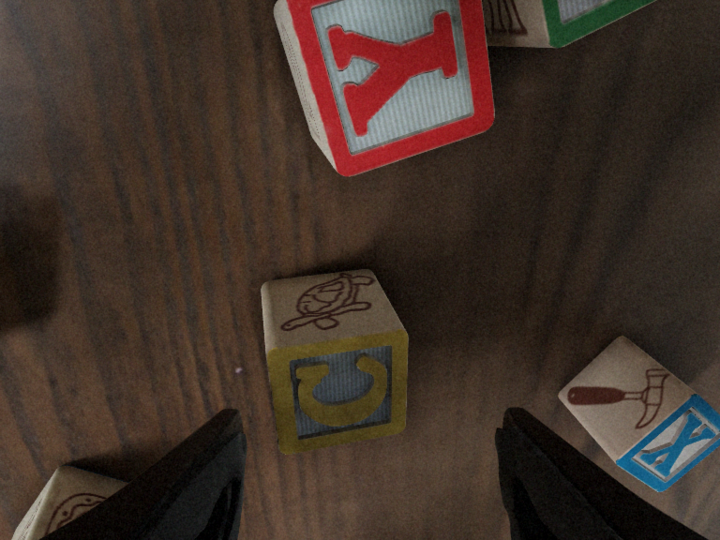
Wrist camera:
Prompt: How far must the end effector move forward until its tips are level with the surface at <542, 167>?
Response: ~50 millimetres

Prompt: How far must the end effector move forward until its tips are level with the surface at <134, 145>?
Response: ~26 millimetres

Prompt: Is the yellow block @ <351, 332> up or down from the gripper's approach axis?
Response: up

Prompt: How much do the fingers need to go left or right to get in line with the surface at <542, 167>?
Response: 45 millimetres to the right

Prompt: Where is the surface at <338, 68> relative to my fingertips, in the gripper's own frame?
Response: 6 millimetres to the left; 69 millimetres up; 5 millimetres forward

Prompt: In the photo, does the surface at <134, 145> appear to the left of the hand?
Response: yes

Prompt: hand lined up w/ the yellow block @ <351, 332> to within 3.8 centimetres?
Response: yes

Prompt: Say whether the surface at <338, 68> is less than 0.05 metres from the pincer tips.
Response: no

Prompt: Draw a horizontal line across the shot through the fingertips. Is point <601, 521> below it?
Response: yes

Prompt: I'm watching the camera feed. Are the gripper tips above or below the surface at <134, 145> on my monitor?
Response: below

